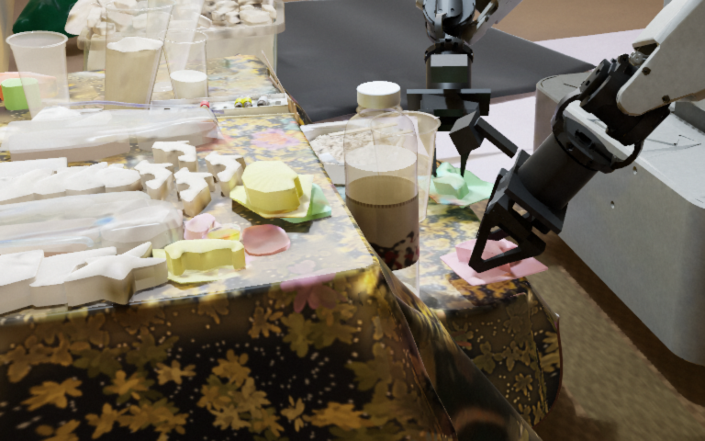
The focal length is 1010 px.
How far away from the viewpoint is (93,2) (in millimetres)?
1873

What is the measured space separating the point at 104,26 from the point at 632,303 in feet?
3.471

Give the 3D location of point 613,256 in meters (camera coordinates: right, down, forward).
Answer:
(0.325, 0.045, 1.252)

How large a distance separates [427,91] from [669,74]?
15.82 inches

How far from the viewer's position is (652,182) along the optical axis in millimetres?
1133

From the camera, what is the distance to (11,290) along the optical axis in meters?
0.768

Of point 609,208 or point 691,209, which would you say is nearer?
point 691,209

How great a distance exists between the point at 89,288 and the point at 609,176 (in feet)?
2.295

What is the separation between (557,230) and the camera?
94.0 centimetres

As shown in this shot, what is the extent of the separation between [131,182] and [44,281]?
19.8cm

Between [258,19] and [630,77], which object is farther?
[258,19]

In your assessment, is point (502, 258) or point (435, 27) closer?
point (502, 258)

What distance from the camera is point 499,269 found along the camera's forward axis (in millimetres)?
1016

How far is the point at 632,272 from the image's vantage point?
1.209m

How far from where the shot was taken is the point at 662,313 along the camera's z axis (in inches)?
45.19

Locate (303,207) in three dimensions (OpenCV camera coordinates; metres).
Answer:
(-0.044, -0.012, 0.894)

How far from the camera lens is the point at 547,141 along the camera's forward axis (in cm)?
95.2

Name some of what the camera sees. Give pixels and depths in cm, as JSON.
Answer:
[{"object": "clear cup", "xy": [179, 66], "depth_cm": 118.5}, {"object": "white-topped beige block", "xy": [183, 180], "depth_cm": 95.5}, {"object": "clear plastic bag", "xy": [138, 124], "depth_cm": 107.3}, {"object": "yellow shell-shaped block", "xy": [277, 179], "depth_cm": 89.5}]
